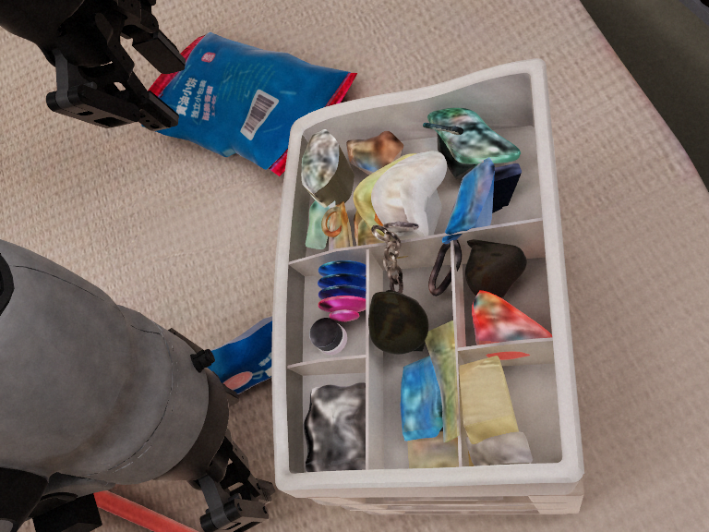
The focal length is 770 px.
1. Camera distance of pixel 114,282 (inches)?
Around 27.7 in.
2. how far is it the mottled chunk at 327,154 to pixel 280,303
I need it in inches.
Around 3.4 in.
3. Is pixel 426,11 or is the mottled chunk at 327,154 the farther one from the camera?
Pixel 426,11.
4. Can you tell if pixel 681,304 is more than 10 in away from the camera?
Yes.
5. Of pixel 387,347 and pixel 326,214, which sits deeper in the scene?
Pixel 326,214.
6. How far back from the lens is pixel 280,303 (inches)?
Around 16.5 in.
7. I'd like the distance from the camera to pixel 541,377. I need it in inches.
Around 15.5 in.
